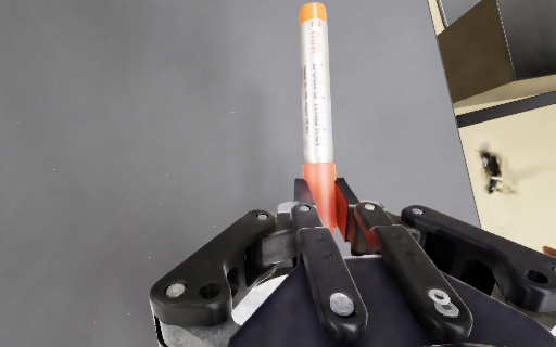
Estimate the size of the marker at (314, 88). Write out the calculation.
True size ≈ 9.4 cm
Opposite edges: (311, 2), (318, 162)
Size in pixels = √((318 - 311)² + (162 - 2)²) = 160 px
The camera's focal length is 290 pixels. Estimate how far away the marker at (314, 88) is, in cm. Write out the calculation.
Depth = focal length · true size / size in pixels = 290 · 9.4 / 160 = 17.0 cm
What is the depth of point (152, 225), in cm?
27.2
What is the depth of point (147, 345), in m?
0.273
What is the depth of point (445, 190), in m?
0.284
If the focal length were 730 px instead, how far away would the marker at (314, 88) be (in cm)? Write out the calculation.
Depth = focal length · true size / size in pixels = 730 · 9.4 / 160 = 42.9 cm
